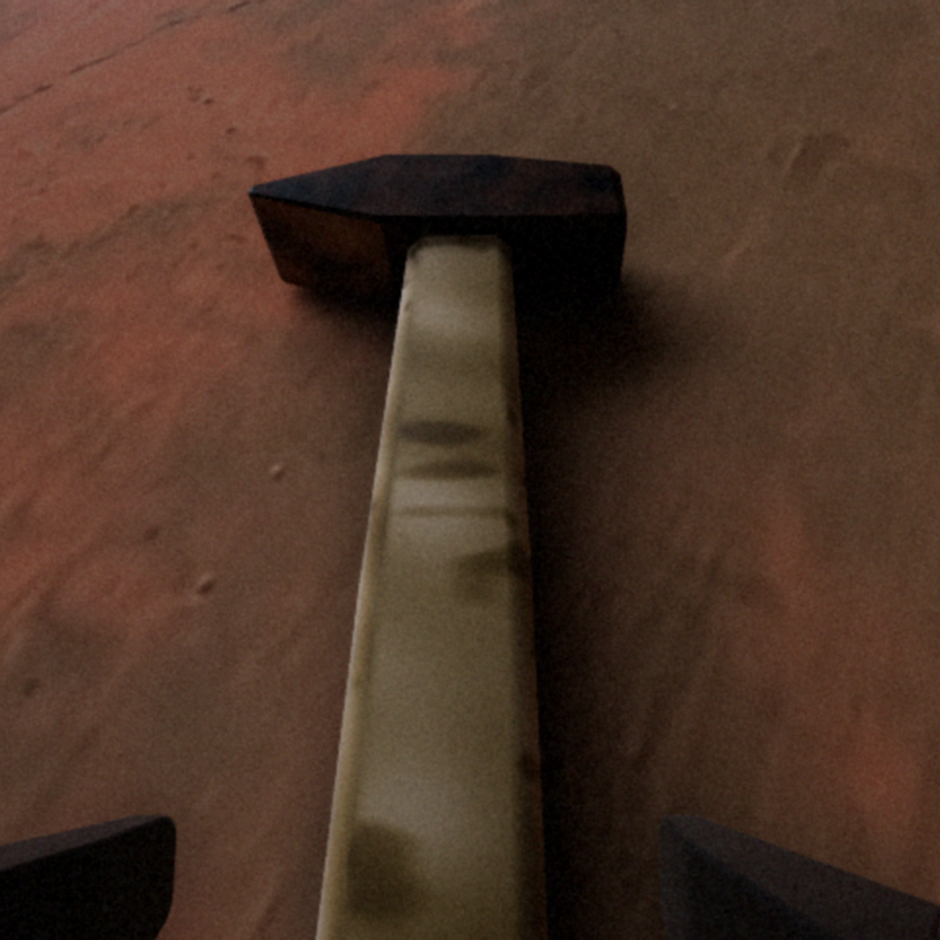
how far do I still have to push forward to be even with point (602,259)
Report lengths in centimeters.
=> 5.0 centimeters
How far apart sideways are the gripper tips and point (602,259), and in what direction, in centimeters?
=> Right by 2.6 centimeters
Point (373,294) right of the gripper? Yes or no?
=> No
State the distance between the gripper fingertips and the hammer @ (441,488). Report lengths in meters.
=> 0.046 meters
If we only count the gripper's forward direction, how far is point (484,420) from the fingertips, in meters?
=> 0.022 meters
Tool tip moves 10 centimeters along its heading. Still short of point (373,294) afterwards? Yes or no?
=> No
